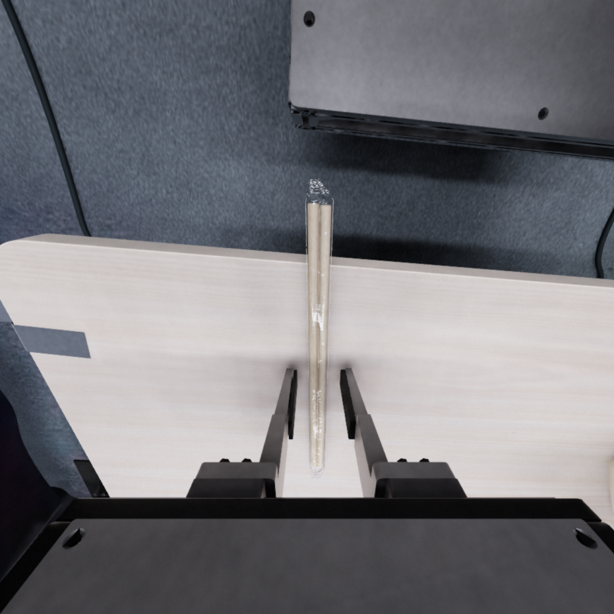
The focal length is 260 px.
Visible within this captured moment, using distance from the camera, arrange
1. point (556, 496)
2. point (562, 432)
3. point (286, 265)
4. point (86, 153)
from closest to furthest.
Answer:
1. point (286, 265)
2. point (562, 432)
3. point (556, 496)
4. point (86, 153)

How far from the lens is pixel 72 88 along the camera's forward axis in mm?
561

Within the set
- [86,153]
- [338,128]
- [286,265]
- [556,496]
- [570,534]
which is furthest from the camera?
[86,153]

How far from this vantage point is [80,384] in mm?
171

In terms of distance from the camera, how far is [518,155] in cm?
60.1

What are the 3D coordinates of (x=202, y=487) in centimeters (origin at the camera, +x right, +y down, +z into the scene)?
(-3.3, 5.8, 8.0)

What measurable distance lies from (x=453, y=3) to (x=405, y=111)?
7.7 centimetres

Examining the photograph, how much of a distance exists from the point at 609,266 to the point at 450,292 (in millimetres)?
973

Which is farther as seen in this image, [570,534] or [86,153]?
[86,153]

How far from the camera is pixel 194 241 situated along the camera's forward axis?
69.5 cm

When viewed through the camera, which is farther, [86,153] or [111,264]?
[86,153]

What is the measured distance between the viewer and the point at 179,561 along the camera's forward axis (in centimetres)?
6.0

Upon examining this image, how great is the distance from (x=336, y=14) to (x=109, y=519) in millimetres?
358

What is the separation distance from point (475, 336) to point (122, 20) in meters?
0.80

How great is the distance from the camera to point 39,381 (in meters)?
0.92

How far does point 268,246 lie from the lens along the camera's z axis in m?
0.70

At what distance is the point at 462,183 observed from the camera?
0.63 metres

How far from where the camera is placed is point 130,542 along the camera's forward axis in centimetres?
6.4

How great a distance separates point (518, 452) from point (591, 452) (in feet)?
0.20

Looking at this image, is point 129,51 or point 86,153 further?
point 86,153

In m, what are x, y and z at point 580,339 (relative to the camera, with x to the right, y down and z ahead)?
(0.168, 0.021, 0.153)

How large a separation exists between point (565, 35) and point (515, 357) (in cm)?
29.9

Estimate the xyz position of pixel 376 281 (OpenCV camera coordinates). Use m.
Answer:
(0.038, -0.013, 0.137)
